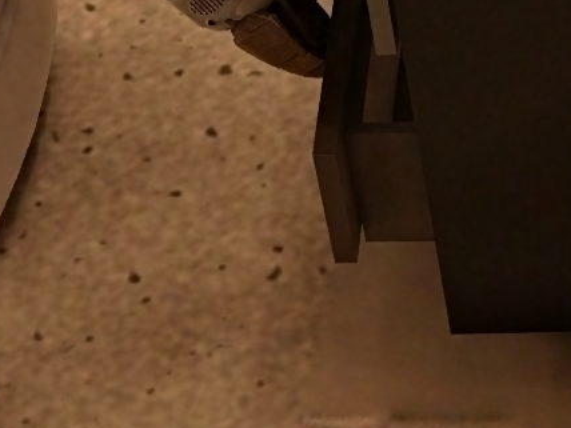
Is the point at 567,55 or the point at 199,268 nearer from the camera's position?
the point at 567,55

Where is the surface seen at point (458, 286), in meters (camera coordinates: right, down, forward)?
(0.145, 0.060, 2.150)

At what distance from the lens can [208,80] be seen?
101.14 inches

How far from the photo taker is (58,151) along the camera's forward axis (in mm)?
2534

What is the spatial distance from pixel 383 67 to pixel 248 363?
0.299m

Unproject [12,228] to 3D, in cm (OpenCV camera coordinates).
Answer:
(-26.3, 1.4, 247.0)

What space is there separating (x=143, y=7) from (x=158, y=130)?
0.186 m

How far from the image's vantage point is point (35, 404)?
231.1 centimetres

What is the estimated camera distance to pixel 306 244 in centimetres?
239.3

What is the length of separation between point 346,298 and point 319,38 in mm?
279

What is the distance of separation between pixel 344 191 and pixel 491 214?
0.121 metres

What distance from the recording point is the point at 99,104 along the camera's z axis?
101.20 inches

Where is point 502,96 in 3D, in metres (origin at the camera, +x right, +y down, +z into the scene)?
(0.167, -0.091, 1.983)

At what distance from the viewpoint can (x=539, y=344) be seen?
2.265m

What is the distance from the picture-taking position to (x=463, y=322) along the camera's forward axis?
218.4 centimetres

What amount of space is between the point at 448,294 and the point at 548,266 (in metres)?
0.093

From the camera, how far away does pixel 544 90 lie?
197.3cm

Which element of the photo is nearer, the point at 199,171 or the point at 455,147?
the point at 455,147

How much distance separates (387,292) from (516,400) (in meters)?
0.179

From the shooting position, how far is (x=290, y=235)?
2.405 m
